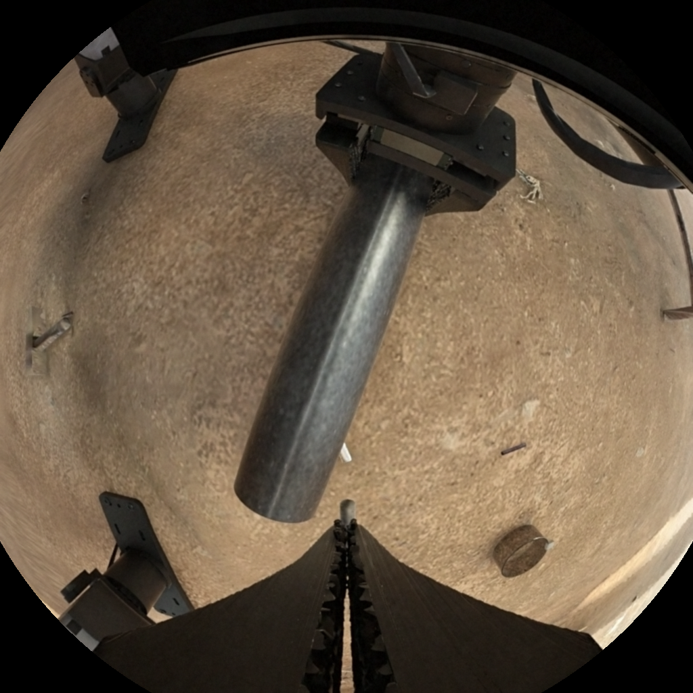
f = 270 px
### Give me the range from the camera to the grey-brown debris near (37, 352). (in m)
approx. 0.173 metres

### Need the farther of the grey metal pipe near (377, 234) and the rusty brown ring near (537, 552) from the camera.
the rusty brown ring

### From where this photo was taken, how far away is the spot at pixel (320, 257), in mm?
approx. 153 millimetres

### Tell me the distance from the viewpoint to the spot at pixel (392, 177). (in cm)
approx. 14.7 centimetres

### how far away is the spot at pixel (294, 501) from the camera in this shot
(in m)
approx. 0.133 metres

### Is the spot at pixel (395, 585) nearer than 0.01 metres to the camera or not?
no

